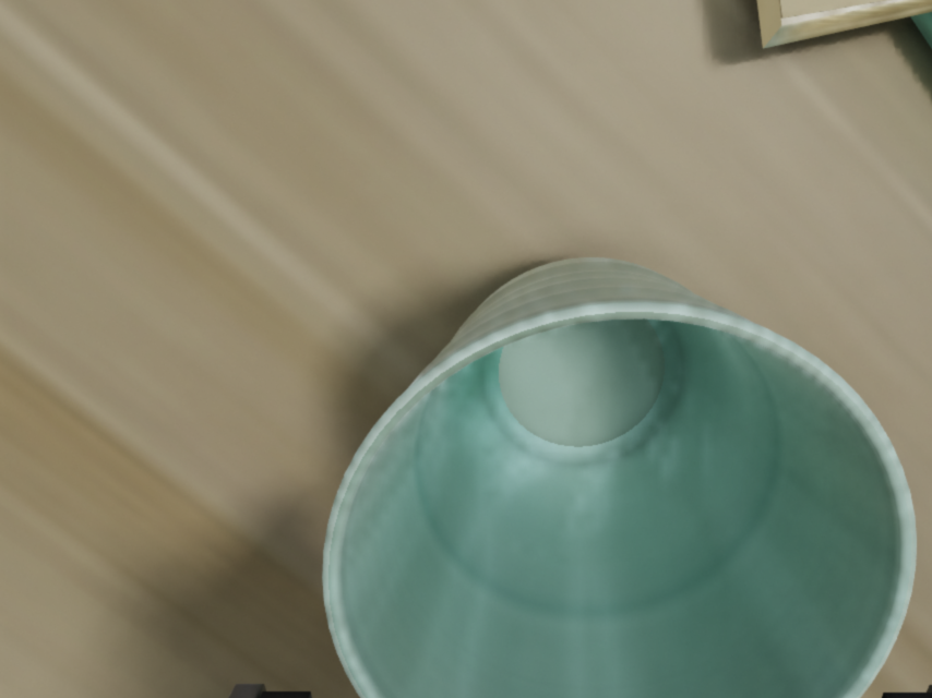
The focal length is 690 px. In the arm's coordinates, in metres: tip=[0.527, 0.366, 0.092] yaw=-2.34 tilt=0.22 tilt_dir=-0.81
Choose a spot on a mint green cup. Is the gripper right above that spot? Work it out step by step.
Mint green cup: pixel (645, 460)
Where the gripper would land: (575, 462)
Offset right in the picture ~ 0.020 m
Offset up in the picture ~ 0.004 m
Picture right, in the arm's axes = (cos(yaw), sin(yaw)) = (cos(-2.34), sin(-2.34)) = (-0.696, -0.718)
Picture up, in the arm's axes = (-sin(yaw), cos(yaw)) = (0.718, -0.696)
Move = offset right * picture right + offset up * picture up = 0.020 * (-0.696, -0.718) + 0.004 * (0.718, -0.696) = (-0.011, -0.017) m
Goal = tip + move = (0.527, 0.366) + (-0.011, -0.017) = (0.516, 0.349) m
Length of the move = sqrt((-0.011)**2 + (-0.017)**2) = 0.02025 m
Lined up (within 0.02 m)? 0.02025 >= 0.02, so no
